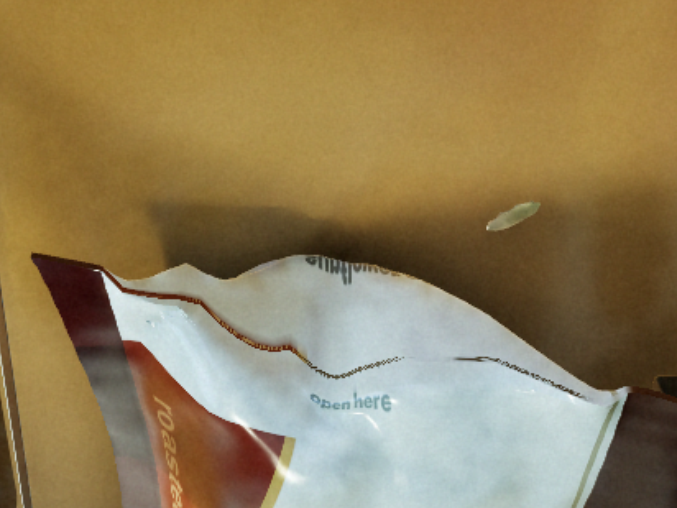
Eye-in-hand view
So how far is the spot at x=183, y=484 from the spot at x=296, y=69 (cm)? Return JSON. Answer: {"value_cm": 5.8}
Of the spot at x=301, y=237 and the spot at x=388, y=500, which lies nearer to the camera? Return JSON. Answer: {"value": "spot at x=388, y=500"}
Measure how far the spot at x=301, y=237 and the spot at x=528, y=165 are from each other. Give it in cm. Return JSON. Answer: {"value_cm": 3.1}
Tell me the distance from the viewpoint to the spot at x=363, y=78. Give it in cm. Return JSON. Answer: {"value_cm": 13.4}
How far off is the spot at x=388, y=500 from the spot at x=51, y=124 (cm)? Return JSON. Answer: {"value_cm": 6.0}
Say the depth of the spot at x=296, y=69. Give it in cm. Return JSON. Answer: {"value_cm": 13.3}
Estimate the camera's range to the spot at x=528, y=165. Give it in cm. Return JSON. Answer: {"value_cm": 14.2}
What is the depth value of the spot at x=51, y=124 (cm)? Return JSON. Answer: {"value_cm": 13.9}
